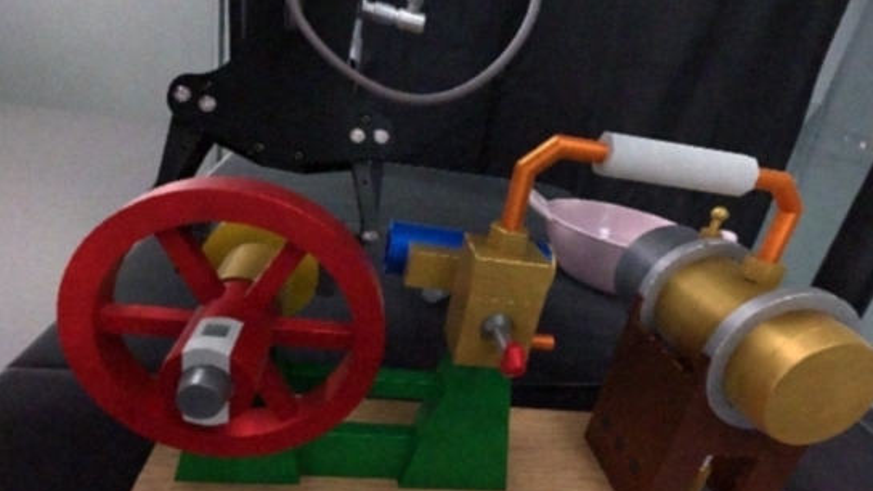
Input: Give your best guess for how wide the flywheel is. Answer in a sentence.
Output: Side to side, the width of the flywheel is about 9.8cm.
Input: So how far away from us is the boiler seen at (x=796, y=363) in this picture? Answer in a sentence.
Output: Looking through the camera, the boiler seen at (x=796, y=363) is about 16.9cm away.
